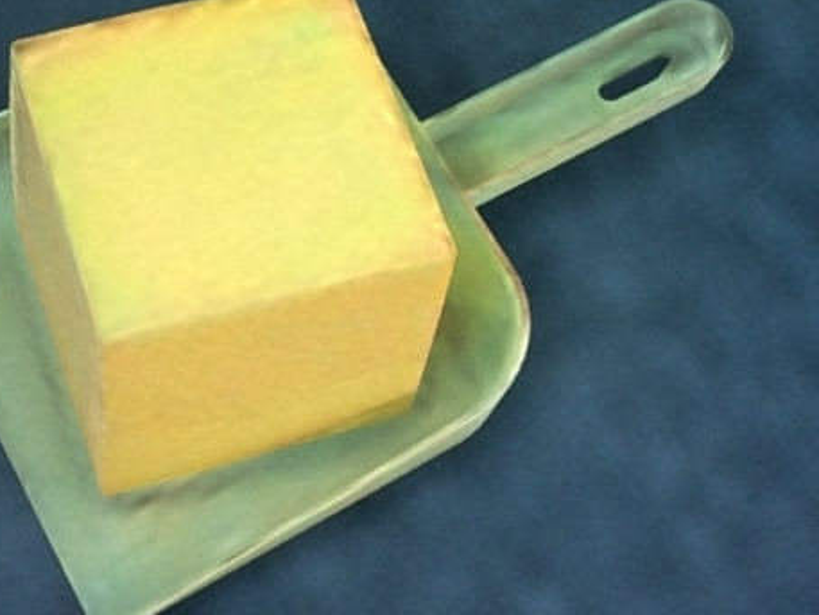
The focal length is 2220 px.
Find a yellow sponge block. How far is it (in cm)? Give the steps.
Pixel: (253, 126)
Endpoints: (172, 5), (293, 445)
Apparent span = √((293 - 172)² + (445 - 5)²) = 456 px
True span ≈ 9.5 cm
Depth = focal length × true span / apparent span = 2220 × 9.5 / 456 = 46.2 cm
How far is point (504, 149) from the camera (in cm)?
49.3
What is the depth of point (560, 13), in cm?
54.3
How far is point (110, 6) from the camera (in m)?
0.530
